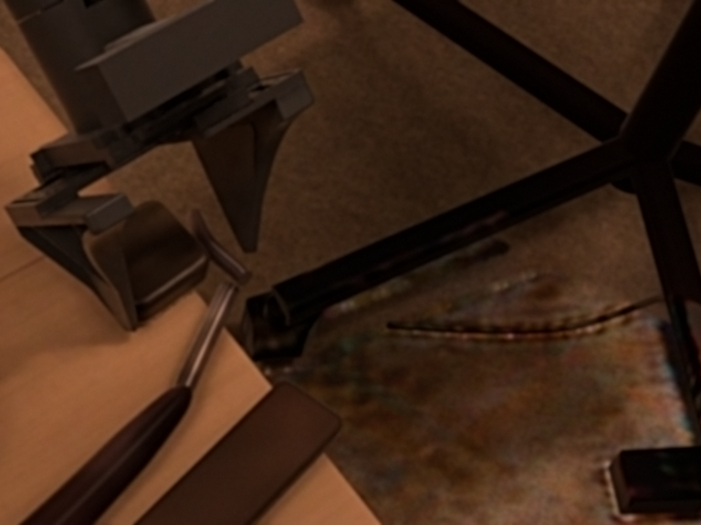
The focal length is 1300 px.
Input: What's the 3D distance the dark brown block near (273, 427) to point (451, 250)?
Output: About 0.58 metres.
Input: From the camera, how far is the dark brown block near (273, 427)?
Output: Its depth is about 0.61 metres.
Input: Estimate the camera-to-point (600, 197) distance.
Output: About 1.36 metres.
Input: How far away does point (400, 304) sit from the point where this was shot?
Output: Point (400, 304) sits about 1.24 metres away.
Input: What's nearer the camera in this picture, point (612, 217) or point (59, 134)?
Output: Point (59, 134) is the nearer one.
